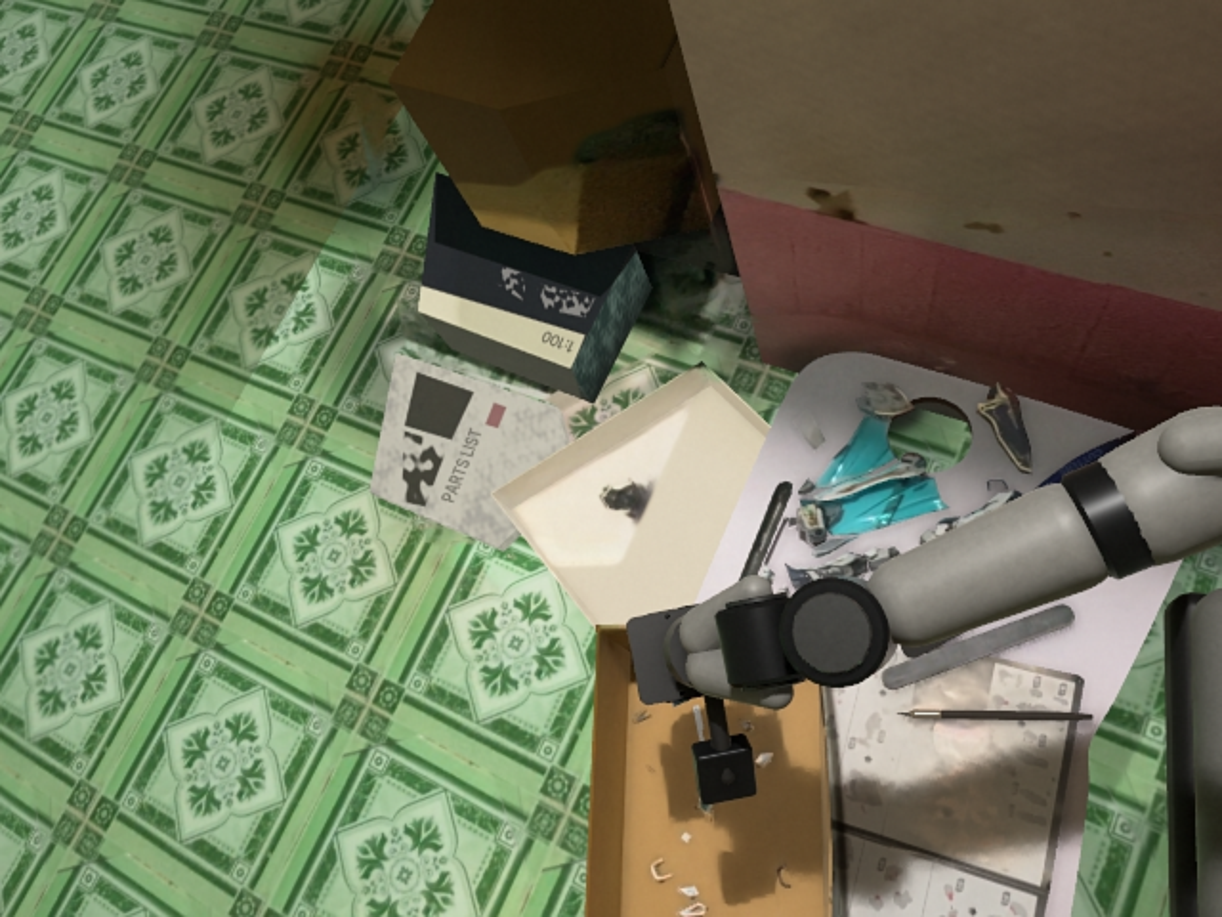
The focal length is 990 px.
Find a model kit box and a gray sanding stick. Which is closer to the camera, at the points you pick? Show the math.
Model kit box: pixel (554, 295), depth ≈ 134.2 cm
Gray sanding stick: pixel (984, 640), depth ≈ 91.4 cm
Compare the depths: 91.4 < 134.2
Closer: gray sanding stick
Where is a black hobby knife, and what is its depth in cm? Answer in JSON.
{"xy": [1041, 713], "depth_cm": 87.7}
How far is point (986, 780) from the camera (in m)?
0.877
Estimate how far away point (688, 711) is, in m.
0.961
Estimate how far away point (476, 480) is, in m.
1.437
